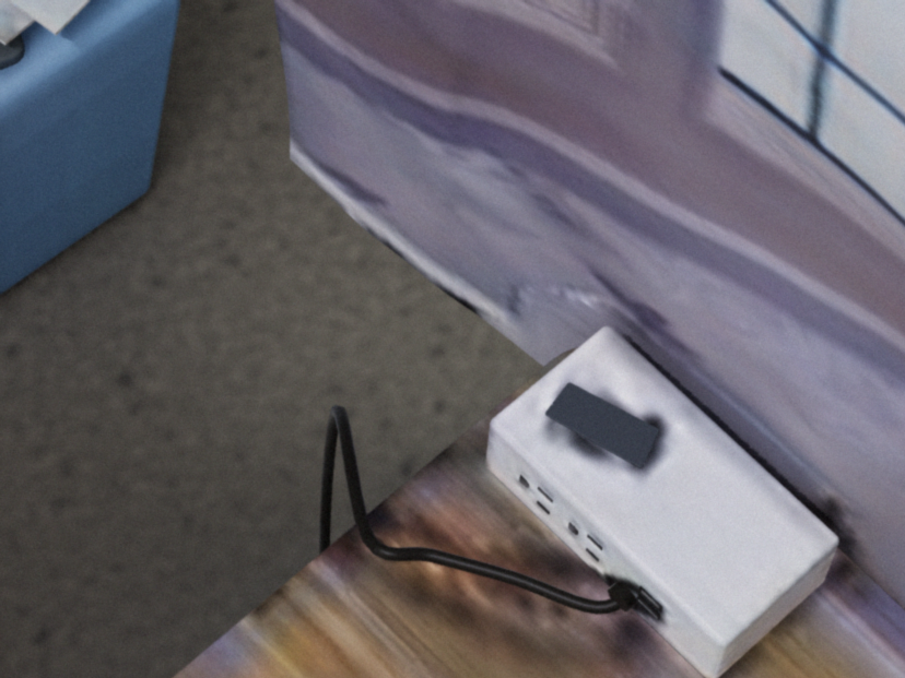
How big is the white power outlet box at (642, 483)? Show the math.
Physical size ≈ 14.3 cm
Edges: (537, 382), (782, 618)
Size in the image = √((782 - 537)² + (618 - 382)²) = 340 px
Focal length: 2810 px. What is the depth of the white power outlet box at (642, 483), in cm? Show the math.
Depth = focal length · physical size / size in the image = 2810 · 14.3 / 340 = 118.2 cm
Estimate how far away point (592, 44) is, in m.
1.056
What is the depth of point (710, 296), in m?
1.132
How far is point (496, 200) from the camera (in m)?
1.207
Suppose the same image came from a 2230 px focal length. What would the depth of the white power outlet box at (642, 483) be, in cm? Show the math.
Depth = focal length · physical size / size in the image = 2230 · 14.3 / 340 = 93.8 cm
